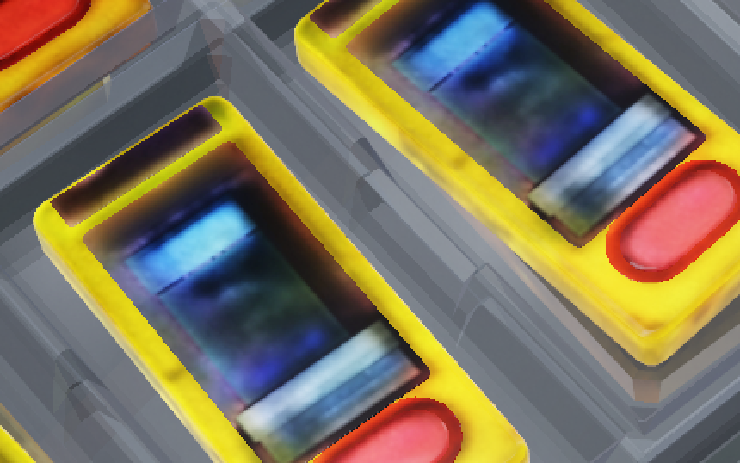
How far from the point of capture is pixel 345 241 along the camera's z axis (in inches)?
29.41

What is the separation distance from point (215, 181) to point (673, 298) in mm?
116

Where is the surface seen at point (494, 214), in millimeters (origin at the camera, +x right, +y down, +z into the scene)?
(30, -4, 750)

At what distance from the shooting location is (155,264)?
74.7cm

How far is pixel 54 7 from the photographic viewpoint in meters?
0.787

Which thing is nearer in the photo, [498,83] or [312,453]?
[312,453]

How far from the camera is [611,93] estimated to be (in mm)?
763

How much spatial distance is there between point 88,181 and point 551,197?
114 mm

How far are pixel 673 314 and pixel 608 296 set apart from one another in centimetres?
1.6

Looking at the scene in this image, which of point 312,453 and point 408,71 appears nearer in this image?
point 312,453

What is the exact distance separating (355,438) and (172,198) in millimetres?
80

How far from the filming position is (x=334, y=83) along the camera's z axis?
2.550ft

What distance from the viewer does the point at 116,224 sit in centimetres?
75.4

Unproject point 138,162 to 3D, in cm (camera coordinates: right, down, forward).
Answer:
(-5.7, -1.7, 76.2)

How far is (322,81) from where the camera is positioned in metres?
0.783

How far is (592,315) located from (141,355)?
0.108 meters

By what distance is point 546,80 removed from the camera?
0.766 meters

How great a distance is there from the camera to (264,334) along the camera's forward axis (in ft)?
2.412

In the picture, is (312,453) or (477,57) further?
(477,57)

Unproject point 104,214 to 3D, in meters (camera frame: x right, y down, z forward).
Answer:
(-0.065, -0.004, 0.756)

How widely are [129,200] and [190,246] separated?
0.068 ft
